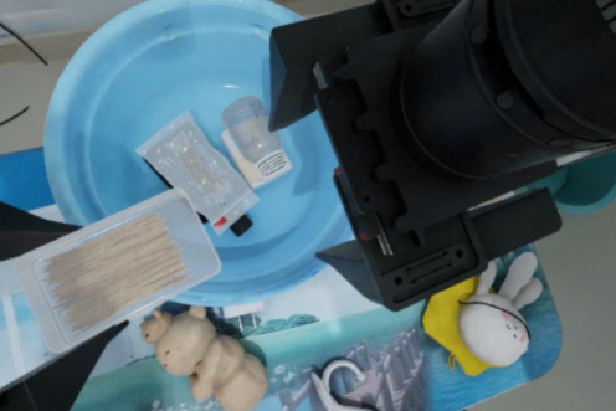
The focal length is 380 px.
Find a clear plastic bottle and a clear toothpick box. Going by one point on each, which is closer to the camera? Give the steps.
Clear plastic bottle: pixel (253, 127), depth: about 34.7 cm
Clear toothpick box: pixel (81, 283), depth: about 19.9 cm
Compare the depths: 19.9 < 34.7
Answer: clear toothpick box
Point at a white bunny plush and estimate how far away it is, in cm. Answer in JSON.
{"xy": [486, 329], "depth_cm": 37.2}
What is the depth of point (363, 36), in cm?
17.2
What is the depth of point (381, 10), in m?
0.173
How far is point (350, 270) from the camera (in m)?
0.177
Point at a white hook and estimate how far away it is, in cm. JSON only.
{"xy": [322, 389], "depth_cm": 35.6}
